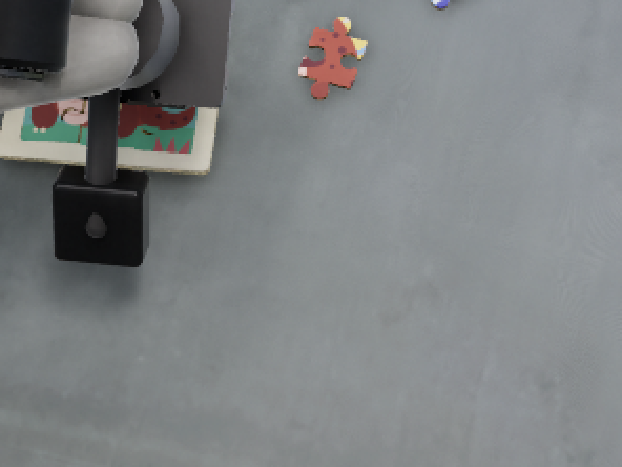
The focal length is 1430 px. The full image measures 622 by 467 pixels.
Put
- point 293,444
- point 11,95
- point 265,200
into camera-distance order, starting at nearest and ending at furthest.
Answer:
point 11,95, point 293,444, point 265,200

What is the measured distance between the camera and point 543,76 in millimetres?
758

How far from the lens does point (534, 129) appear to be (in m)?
0.75

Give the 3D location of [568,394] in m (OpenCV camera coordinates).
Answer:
(0.125, 0.078, 0.695)

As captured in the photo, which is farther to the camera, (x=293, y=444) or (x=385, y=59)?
(x=385, y=59)

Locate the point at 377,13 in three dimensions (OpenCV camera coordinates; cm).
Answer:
(3.6, -12.0, 77.5)

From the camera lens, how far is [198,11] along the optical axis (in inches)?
26.04

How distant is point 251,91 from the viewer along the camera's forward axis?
0.76 m

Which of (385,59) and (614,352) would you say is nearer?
(614,352)

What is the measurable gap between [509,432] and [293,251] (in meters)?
0.14

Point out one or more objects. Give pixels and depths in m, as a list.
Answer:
- wooden puzzle board (181,165): 0.739 m

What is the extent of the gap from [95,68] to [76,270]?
0.16 m

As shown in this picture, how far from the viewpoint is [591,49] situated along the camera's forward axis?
763 millimetres

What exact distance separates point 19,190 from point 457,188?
0.23 meters

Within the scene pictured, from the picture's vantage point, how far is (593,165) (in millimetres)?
738

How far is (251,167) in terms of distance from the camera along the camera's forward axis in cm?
74.4

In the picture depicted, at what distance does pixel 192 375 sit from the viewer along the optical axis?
70.4cm

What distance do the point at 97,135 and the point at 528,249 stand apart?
0.23 metres
